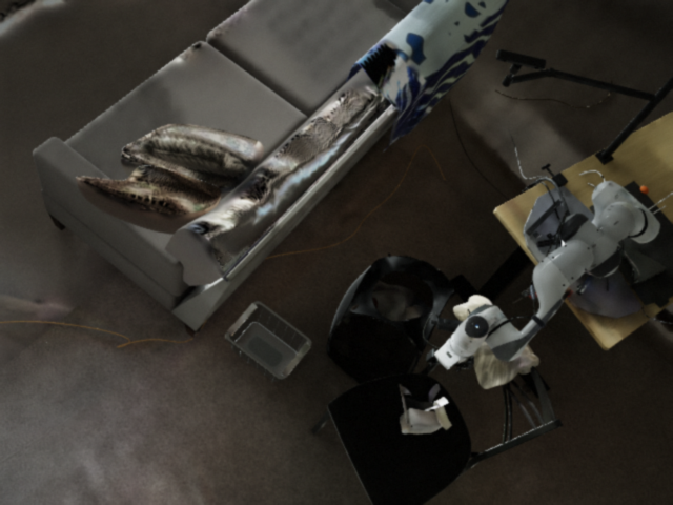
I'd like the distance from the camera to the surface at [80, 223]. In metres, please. about 2.93 m
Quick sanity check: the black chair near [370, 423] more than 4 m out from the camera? no
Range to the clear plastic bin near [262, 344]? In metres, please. about 3.15 m
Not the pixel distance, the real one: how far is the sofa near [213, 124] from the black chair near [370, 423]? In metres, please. about 1.43 m
